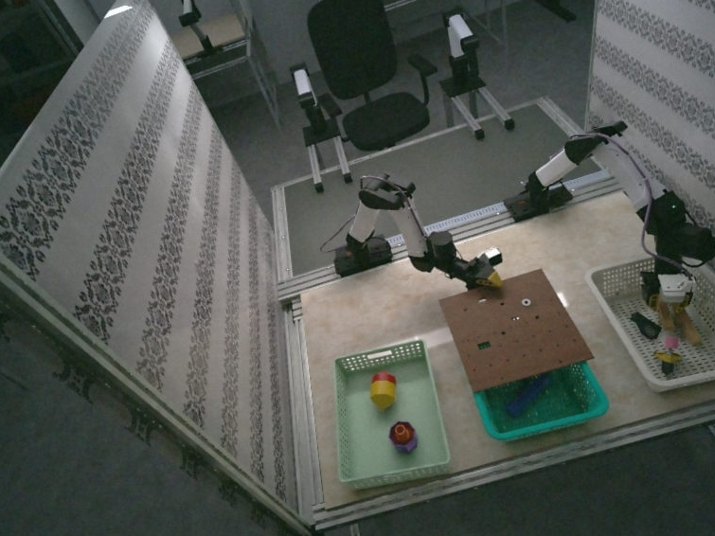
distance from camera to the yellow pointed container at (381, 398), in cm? 121.0 cm.
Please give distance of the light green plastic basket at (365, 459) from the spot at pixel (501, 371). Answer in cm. 39.4 cm.
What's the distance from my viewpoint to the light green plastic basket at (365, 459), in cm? 117.1 cm.
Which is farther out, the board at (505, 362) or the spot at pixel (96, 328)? The board at (505, 362).
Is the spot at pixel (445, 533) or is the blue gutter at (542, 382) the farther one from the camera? The spot at pixel (445, 533).
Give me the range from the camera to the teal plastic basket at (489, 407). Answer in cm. 116.3 cm.
